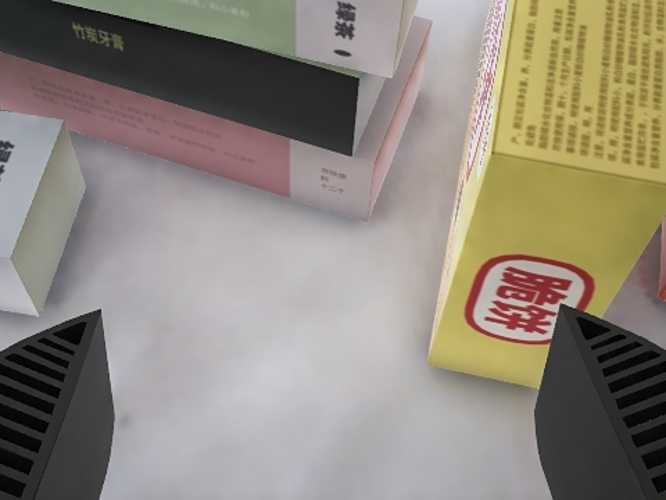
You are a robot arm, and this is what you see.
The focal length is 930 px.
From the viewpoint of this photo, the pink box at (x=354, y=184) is 317 mm away.
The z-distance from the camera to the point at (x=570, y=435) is 138 mm.
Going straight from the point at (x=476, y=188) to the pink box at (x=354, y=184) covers 91 mm.
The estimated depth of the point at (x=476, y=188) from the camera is 230 mm.
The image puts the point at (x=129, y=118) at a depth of 330 mm.
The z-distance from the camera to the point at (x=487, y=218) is 230 mm.
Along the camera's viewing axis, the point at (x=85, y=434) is 133 mm out.
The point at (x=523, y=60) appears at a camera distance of 224 mm.
